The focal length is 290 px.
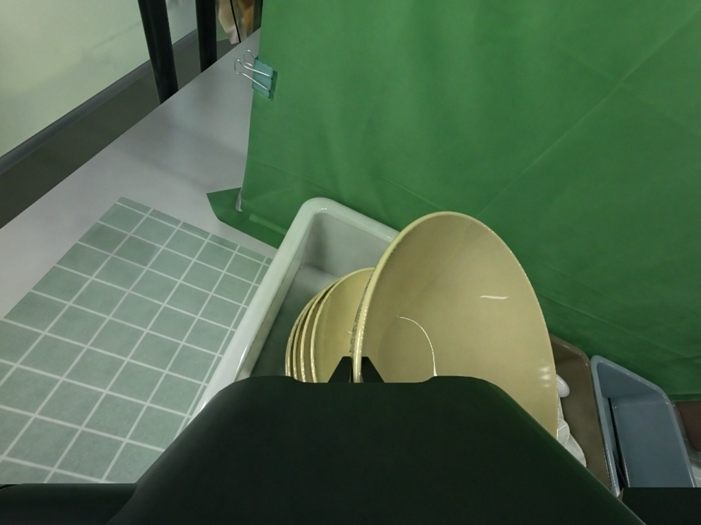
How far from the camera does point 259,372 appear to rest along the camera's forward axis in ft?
1.325

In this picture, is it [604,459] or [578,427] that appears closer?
[604,459]

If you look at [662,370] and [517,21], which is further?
[662,370]

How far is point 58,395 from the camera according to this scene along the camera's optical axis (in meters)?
0.326

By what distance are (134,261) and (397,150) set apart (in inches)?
15.57

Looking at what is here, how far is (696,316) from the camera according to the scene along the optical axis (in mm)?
416

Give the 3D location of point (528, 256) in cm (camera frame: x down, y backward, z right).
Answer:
(-0.8, -41.0, 25.5)

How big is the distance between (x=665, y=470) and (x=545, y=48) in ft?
2.540

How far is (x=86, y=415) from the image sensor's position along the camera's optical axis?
327 mm

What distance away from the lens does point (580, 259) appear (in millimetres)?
388

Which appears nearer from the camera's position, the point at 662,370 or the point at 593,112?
the point at 593,112

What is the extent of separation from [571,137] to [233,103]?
2.023 feet

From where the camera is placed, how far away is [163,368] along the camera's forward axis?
0.372 metres

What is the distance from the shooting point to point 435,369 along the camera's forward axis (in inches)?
10.53

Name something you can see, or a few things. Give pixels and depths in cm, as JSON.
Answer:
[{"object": "blue box", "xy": [650, 439], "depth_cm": 56.9}]

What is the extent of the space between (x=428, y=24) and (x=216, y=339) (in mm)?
432

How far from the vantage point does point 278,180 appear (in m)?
0.421

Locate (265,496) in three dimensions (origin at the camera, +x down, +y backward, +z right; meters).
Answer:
(0.017, -0.021, -0.006)
